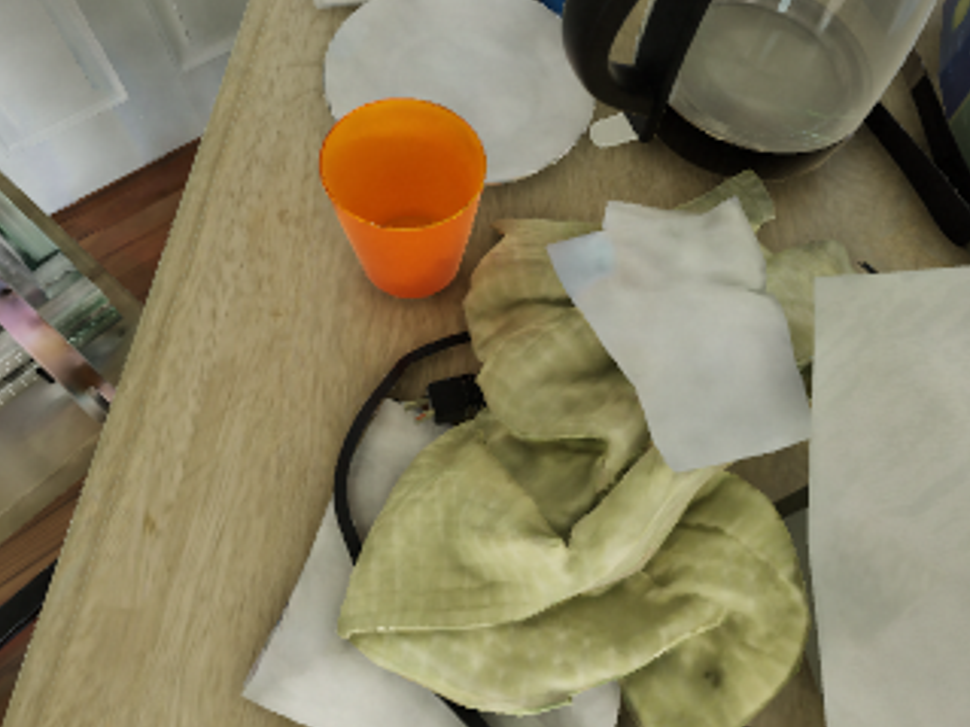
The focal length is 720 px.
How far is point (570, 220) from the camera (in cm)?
42.0
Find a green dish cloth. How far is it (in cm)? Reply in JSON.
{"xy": [542, 552], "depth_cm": 26.6}
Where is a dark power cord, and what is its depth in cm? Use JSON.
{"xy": [342, 466], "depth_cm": 33.6}
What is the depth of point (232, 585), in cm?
33.1
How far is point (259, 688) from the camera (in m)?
0.291
